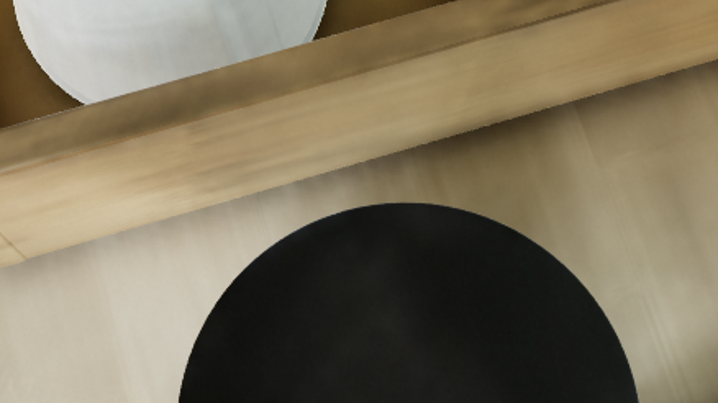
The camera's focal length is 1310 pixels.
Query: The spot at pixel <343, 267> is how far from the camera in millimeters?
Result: 139 millimetres
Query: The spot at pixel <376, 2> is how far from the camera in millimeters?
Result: 256 millimetres
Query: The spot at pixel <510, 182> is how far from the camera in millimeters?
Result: 258 millimetres
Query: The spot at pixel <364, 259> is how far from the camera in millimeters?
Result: 140 millimetres
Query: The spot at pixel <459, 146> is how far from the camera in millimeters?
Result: 259 millimetres
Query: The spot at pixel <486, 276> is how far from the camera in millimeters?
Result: 139 millimetres
